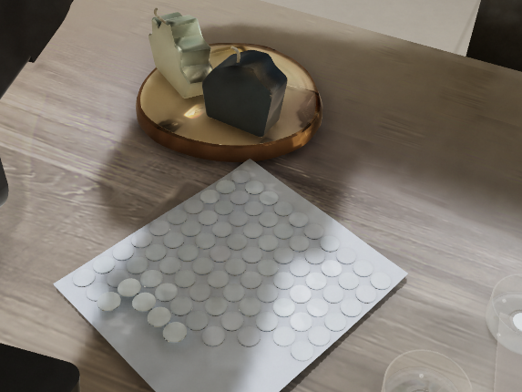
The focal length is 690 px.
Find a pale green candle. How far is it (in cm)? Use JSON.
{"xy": [183, 66], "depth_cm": 39.3}
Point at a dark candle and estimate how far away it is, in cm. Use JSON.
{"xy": [251, 108], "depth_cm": 37.8}
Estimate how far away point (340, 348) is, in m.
0.309
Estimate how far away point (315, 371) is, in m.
0.299
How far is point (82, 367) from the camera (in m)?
0.292
